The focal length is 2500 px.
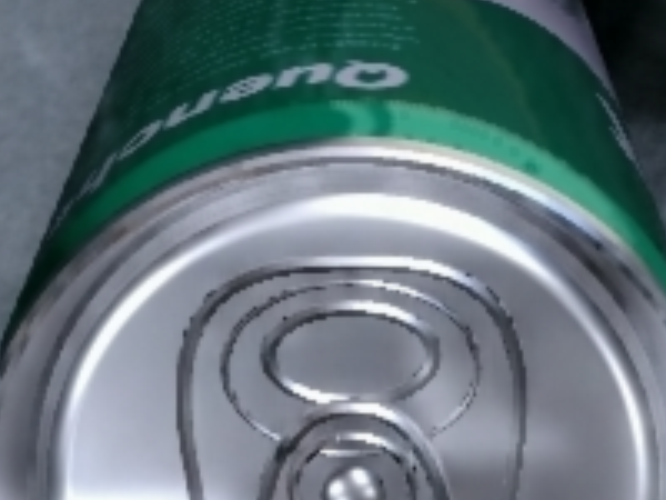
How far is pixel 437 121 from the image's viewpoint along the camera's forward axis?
16.8 centimetres

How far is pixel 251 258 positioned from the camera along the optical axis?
16.7 centimetres

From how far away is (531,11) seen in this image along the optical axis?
21.7cm

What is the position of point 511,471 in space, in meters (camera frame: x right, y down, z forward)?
(0.012, 0.015, 0.171)

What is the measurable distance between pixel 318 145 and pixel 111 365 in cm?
2.2

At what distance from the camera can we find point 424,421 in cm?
17.0

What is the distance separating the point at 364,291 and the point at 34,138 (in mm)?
136

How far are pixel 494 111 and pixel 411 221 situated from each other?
0.041 ft

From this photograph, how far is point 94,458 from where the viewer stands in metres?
0.17

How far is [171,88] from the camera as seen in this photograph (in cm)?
18.9

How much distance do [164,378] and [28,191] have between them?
133 millimetres

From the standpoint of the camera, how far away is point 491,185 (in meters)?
0.16

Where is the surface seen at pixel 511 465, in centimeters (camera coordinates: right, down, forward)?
(1.2, 1.5, 17.1)

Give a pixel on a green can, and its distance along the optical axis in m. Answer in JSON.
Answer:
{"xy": [218, 481], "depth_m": 0.172}

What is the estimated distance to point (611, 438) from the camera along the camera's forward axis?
0.17m
